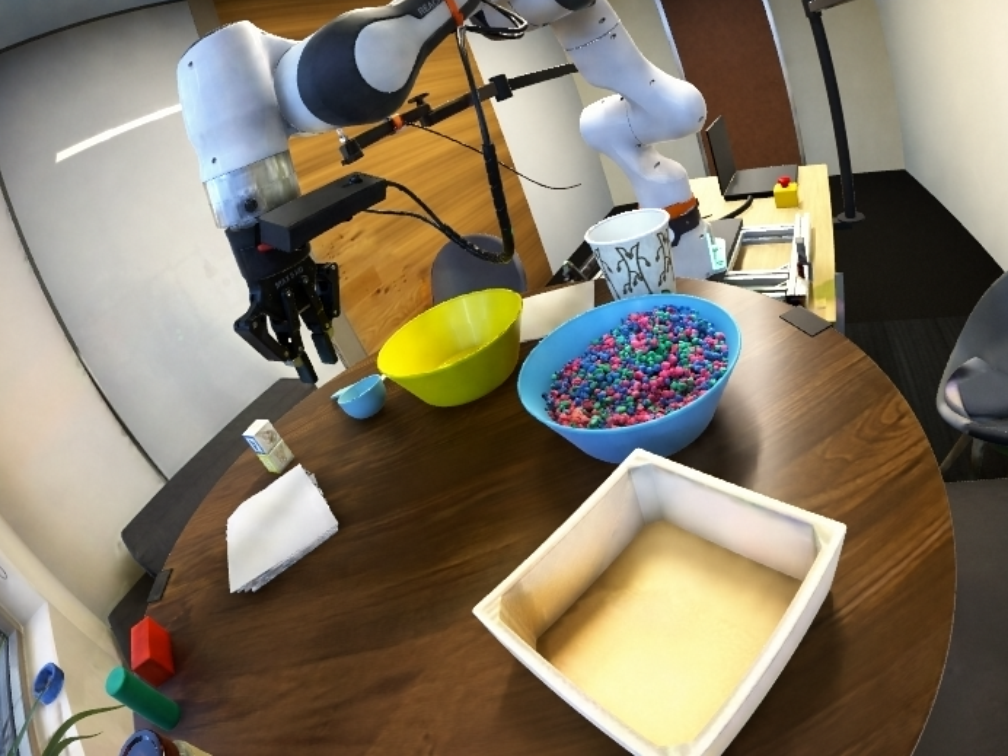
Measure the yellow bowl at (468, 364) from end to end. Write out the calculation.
Actual size: about 14.1 cm
Edge pixels: (396, 383), (521, 320)
Size in pixels = sqrt((521 - 396)^2 + (383 - 320)^2) = 140 px
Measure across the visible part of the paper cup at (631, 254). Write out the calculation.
Actual size: about 7.5 cm
Edge pixels: (595, 259), (671, 250)
Size in pixels = sqrt((671 - 595)^2 + (259 - 250)^2) = 77 px
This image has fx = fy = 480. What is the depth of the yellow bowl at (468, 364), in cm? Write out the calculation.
Distance = focal length * actual size / size in pixels = 480 * 14.1 / 140 = 48.3 cm
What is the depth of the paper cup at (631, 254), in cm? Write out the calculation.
Distance = focal length * actual size / size in pixels = 480 * 7.5 / 77 = 46.8 cm
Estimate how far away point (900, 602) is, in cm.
16.8
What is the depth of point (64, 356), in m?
1.033
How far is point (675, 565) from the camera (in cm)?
24.8
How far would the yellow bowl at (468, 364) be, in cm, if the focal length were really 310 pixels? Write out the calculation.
Distance = focal length * actual size / size in pixels = 310 * 14.1 / 140 = 31.2 cm
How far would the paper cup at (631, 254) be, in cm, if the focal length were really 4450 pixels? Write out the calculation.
Distance = focal length * actual size / size in pixels = 4450 * 7.5 / 77 = 433.4 cm
